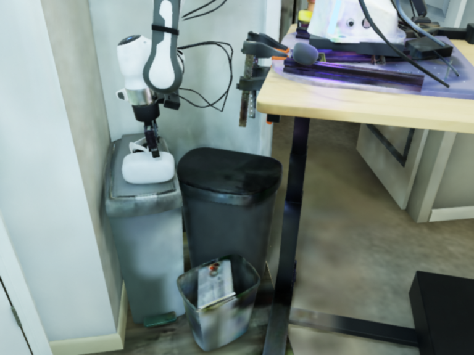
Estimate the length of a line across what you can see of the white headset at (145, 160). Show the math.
True size ~ 15.9 cm
Edge pixels: (123, 160), (173, 160)
Size in the image = 173 - 123 = 50 px
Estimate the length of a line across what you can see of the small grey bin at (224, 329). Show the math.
True size ~ 30.8 cm
Edge pixels: (208, 261), (238, 337)
Size in the image = sqrt((238 - 208)**2 + (337 - 261)**2) = 82 px
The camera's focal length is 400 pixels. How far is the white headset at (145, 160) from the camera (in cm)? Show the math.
Depth = focal length * true size / size in the image = 400 * 15.9 / 50 = 127.2 cm
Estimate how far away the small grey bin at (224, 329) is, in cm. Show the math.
Depth = focal length * true size / size in the image = 400 * 30.8 / 82 = 150.2 cm
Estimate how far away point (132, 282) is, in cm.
143.9
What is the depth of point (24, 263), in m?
1.226
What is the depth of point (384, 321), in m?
1.600
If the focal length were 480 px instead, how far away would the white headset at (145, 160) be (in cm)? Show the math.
Depth = focal length * true size / size in the image = 480 * 15.9 / 50 = 152.6 cm
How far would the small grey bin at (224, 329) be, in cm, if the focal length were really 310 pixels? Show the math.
Depth = focal length * true size / size in the image = 310 * 30.8 / 82 = 116.4 cm
